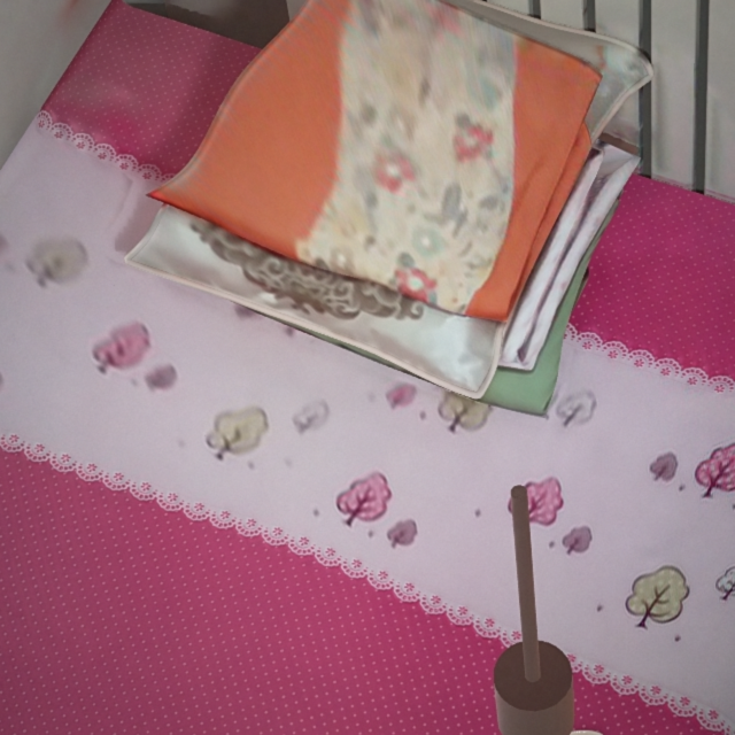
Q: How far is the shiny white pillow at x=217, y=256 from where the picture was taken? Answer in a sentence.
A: The distance between the camera and the shiny white pillow at x=217, y=256 comes out to 12.9 feet.
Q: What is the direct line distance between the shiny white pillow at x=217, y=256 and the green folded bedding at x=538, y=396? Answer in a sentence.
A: The real-world distance between the shiny white pillow at x=217, y=256 and the green folded bedding at x=538, y=396 is approximately 1.5 feet.
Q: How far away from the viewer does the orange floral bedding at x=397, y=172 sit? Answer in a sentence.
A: From where the picture was taken, the orange floral bedding at x=397, y=172 is about 12.7 feet away.
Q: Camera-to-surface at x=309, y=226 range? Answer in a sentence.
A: The estimated depth of the surface at x=309, y=226 from the camera is 12.7 feet.
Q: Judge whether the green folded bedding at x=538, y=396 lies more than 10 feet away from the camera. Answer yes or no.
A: yes
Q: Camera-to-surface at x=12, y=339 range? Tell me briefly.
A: The camera depth at the surface at x=12, y=339 is 13.5 feet.
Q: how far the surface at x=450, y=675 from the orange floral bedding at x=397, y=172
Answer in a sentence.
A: The segment joining the surface at x=450, y=675 and the orange floral bedding at x=397, y=172 has a length of 2.2 feet.
